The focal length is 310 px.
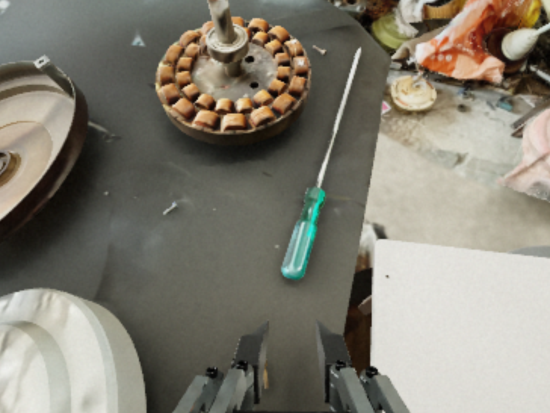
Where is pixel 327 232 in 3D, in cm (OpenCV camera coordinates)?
(4.7, 2.3, 26.6)

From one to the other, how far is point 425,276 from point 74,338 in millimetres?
424

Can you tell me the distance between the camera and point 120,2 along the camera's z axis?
1.354 feet

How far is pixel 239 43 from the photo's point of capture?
0.259 meters

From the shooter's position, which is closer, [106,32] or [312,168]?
[312,168]

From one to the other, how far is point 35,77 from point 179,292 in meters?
0.266

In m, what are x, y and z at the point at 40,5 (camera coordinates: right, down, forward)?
(-0.300, -0.258, 0.417)

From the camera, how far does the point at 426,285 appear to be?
432 mm

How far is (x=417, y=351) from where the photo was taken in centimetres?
39.4

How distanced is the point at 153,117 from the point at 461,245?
3.342 feet

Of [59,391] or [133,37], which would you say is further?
[133,37]

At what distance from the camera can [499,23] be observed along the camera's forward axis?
1.169 m

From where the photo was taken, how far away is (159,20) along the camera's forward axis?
1.294 ft

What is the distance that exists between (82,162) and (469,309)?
509mm

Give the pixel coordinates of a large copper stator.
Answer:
(212, 79)

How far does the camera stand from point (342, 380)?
12.1 cm

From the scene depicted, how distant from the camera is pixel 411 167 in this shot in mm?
1116

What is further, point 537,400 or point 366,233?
point 366,233
